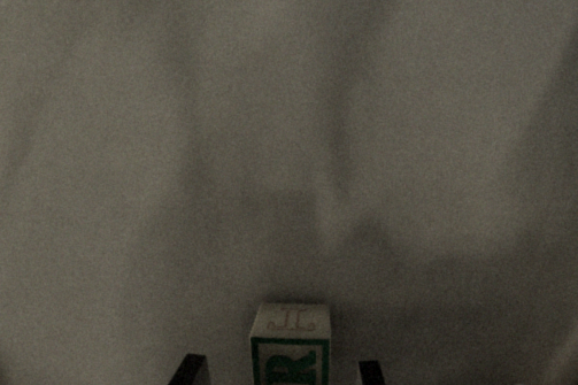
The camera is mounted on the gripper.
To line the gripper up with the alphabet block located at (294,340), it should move 0.4 centimeters to the right and 1.2 centimeters up.
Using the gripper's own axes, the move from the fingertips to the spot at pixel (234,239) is 2.3 centimeters to the left, 4.3 centimeters up and 3.7 centimeters forward.
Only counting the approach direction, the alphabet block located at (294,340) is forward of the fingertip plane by 0.6 centimeters.
